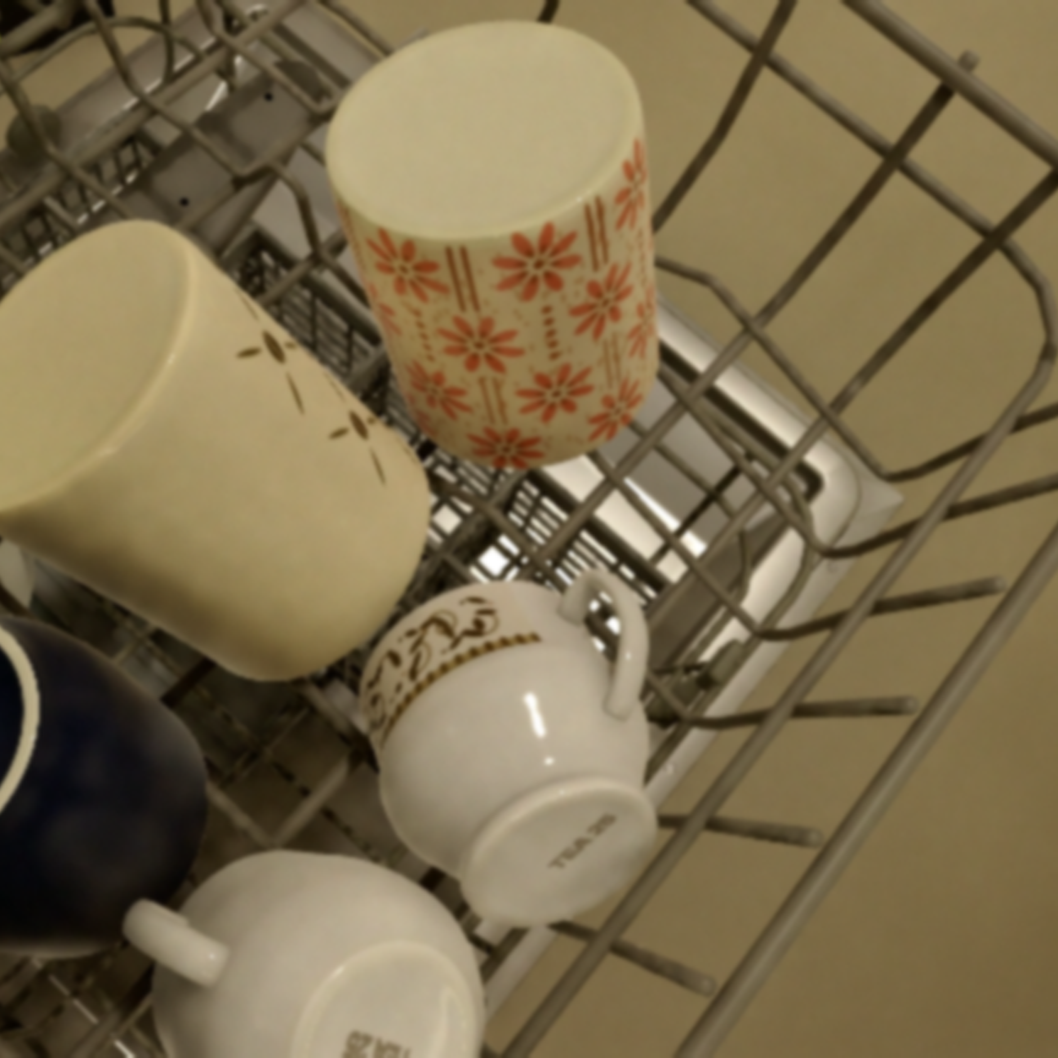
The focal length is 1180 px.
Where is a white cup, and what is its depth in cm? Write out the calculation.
Pixel: (466, 689)
Endpoints: (493, 580), (534, 925)
Size in pixels = sqrt((534 - 493)**2 + (925 - 580)**2) = 347 px
True size ~ 8.3 cm
Distance = focal length * true size / size in pixels = 1180 * 8.3 / 347 = 28.2 cm
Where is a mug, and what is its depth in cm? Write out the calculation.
Pixel: (547, 331)
Endpoints: (475, 25), (512, 469)
Size in pixels = sqrt((512 - 475)**2 + (469 - 25)**2) = 446 px
True size ~ 12.0 cm
Distance = focal length * true size / size in pixels = 1180 * 12.0 / 446 = 31.7 cm
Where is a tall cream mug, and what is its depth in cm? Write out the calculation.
Pixel: (270, 574)
Endpoints: (79, 582), (298, 345)
Size in pixels = sqrt((298 - 79)**2 + (582 - 345)**2) = 323 px
True size ~ 7.4 cm
Distance = focal length * true size / size in pixels = 1180 * 7.4 / 323 = 27.0 cm
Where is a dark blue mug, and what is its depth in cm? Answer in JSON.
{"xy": [89, 814], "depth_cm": 24.5}
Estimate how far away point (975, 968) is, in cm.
83.5
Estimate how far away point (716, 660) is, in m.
0.542
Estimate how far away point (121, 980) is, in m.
0.625
